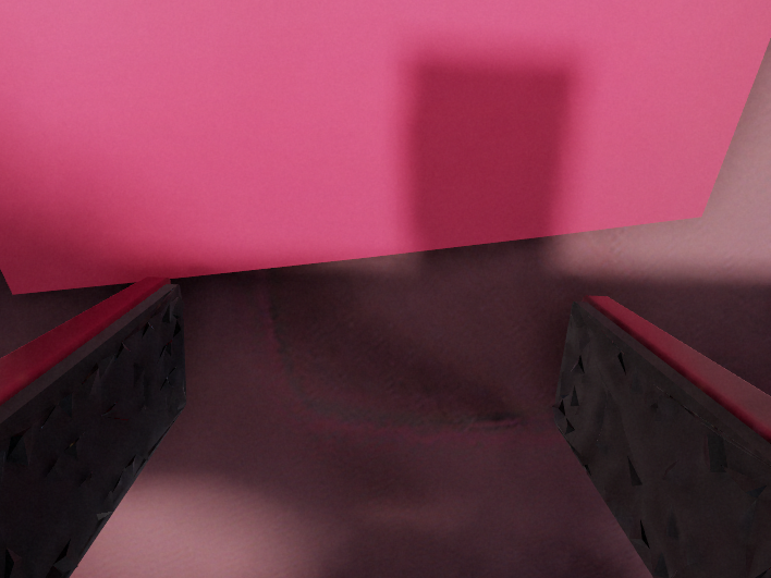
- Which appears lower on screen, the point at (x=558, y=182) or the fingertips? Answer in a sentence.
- The fingertips are lower in the photo.
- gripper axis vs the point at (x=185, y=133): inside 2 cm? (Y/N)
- N
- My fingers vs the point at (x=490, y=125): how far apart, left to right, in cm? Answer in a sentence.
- The side offset from the fingertips to the point at (x=490, y=125) works out to 2.0 cm to the right.
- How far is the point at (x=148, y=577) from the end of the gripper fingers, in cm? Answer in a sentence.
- The Euclidean distance from the gripper fingertips to the point at (x=148, y=577) is 10.0 cm.
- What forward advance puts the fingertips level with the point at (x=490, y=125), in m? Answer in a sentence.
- The approach-axis offset between the TCP and the point at (x=490, y=125) is 0.014 m.
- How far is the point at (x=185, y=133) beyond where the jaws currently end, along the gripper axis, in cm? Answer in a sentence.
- Counting only the direction the gripper points, the point at (x=185, y=133) is ahead of the jaw tips by 0.9 cm.
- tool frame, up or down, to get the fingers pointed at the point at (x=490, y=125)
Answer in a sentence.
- For pointing at the point at (x=490, y=125), the required vertical shift in the gripper frame is up.
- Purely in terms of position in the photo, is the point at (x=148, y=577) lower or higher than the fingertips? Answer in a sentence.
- The point at (x=148, y=577) is lower in the photo.
